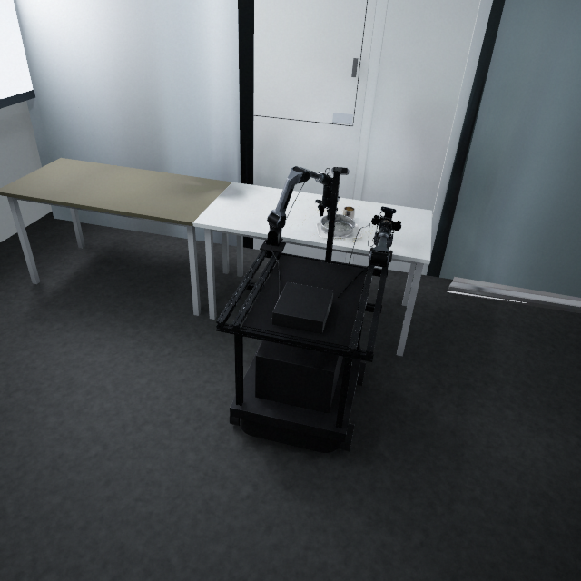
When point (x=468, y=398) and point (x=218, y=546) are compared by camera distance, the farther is point (x=468, y=398).
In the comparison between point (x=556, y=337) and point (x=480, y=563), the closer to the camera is point (x=480, y=563).
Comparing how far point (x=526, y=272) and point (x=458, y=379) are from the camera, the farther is point (x=526, y=272).
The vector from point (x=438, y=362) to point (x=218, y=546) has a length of one hundred seventy-six centimetres.
